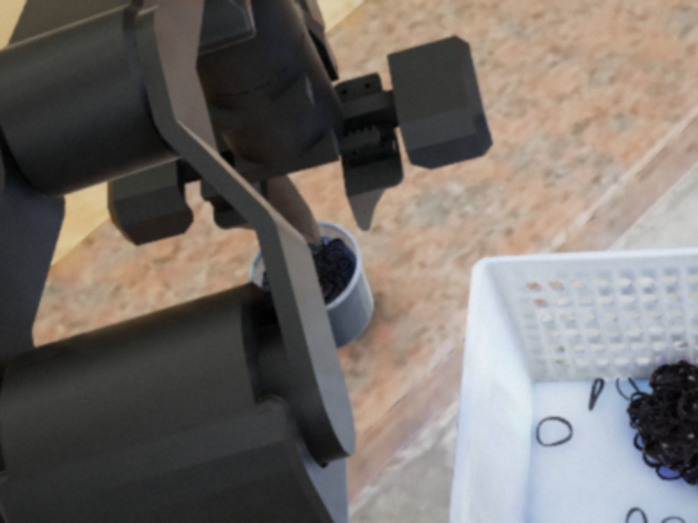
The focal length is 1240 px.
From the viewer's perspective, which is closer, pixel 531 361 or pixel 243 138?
pixel 243 138

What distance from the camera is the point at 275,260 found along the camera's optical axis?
10.98 inches

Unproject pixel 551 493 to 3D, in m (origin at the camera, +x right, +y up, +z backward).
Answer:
(0.106, -0.121, -0.651)

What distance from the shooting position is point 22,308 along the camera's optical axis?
1.042ft

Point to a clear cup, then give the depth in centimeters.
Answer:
(349,324), 83.0 centimeters

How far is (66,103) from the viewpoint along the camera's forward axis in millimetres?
293

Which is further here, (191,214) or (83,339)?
(191,214)

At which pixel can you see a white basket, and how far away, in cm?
[490, 451], 59.5 cm

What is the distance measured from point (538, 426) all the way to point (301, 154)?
0.212 metres

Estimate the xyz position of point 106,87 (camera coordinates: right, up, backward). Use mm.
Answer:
(-57, 41, -292)

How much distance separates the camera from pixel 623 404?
0.669m

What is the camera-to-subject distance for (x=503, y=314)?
64.1 cm

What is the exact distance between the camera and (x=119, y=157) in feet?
0.989

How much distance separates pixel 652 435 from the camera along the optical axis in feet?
2.048

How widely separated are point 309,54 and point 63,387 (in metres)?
0.296

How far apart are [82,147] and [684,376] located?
0.424 metres

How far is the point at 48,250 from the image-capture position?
324 mm

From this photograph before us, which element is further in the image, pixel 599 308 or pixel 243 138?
pixel 599 308

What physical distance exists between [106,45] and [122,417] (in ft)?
0.292
